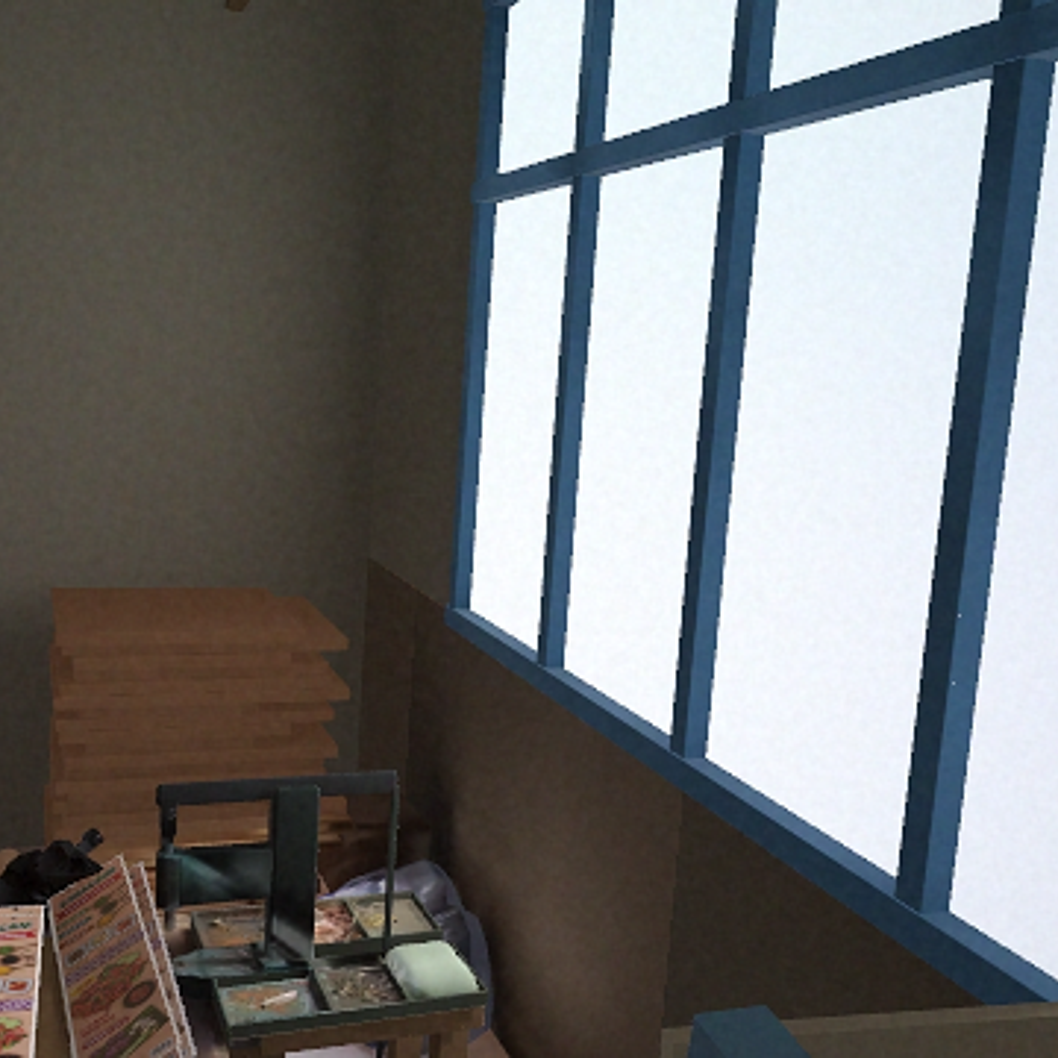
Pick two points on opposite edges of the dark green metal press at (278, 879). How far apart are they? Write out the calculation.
Real size ≈ 27.9 cm
Edges: (273, 775), (284, 969)
Size in pixels = √((284 − 273)² + (969 − 775)²) = 194 px
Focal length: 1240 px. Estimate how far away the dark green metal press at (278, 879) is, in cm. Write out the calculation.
Distance from the camera = focal length × real size ÷ size in pixels = 1240 × 27.9 ÷ 194 = 178.3 cm
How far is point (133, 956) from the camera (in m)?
1.724
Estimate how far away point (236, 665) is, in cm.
314.2
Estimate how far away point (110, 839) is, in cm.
311.4
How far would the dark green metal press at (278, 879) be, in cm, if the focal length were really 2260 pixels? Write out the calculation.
Distance from the camera = focal length × real size ÷ size in pixels = 2260 × 27.9 ÷ 194 = 325.0 cm
